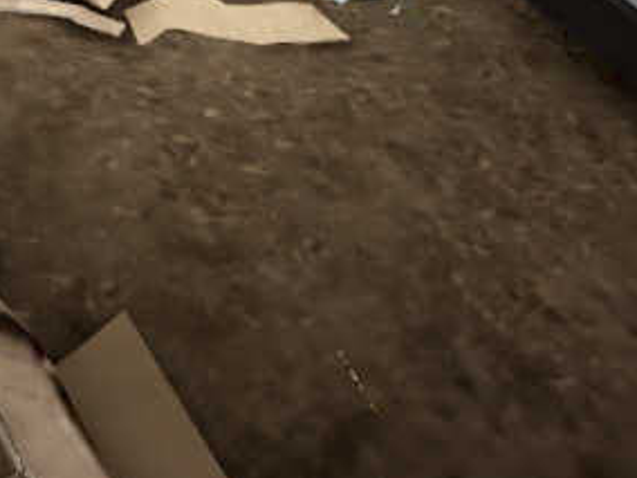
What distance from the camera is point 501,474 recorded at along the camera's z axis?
1.692ft

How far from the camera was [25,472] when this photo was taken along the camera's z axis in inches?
16.40

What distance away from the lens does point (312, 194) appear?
2.034 ft

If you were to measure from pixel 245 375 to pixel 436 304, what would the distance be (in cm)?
12.3

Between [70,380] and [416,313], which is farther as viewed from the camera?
[416,313]

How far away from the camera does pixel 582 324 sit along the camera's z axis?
0.596m

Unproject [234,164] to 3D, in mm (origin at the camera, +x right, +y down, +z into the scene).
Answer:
(-50, -44, 622)

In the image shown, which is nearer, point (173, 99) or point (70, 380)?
point (70, 380)

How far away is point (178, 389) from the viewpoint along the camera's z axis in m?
0.499

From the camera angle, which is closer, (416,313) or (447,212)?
(416,313)

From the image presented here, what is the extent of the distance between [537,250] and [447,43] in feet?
0.662

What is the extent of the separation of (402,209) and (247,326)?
5.46 inches

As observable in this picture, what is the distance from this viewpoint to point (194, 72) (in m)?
0.694

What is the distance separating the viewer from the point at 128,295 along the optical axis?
532 millimetres

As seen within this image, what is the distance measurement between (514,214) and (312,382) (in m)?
0.192

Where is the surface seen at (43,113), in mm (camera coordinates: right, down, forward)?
(-166, -76, 619)

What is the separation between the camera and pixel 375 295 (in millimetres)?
576
